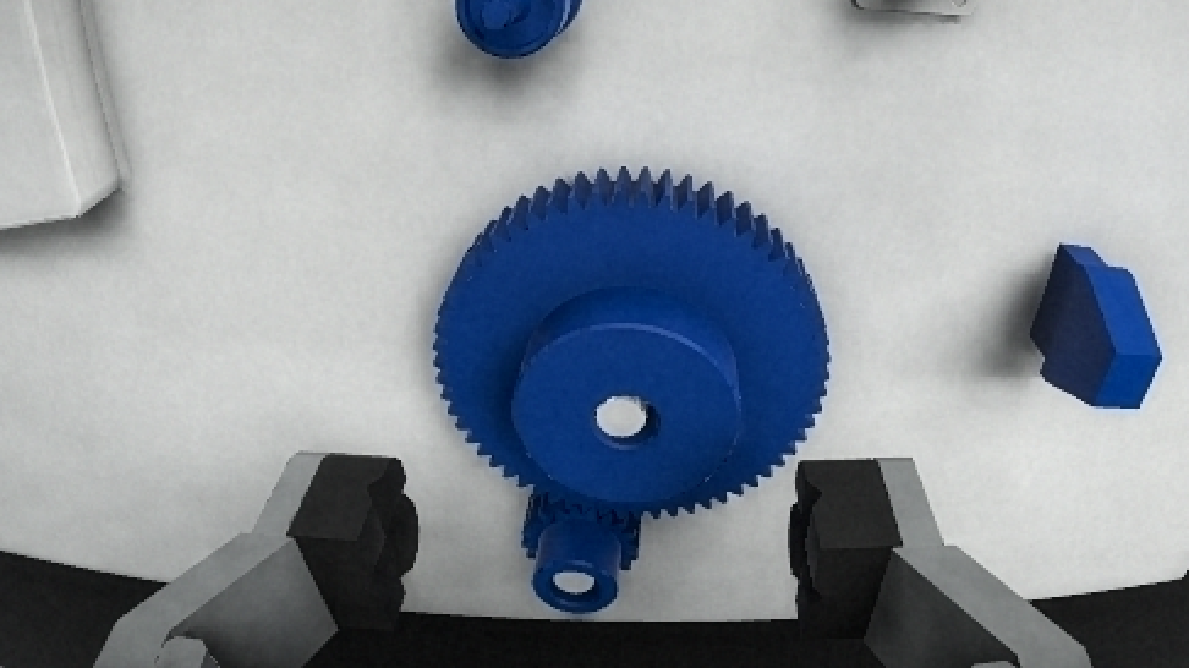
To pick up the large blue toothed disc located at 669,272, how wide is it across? About 60 mm.
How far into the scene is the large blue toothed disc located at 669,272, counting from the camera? Somewhere near 108 mm.
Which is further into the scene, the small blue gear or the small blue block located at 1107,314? The small blue gear.
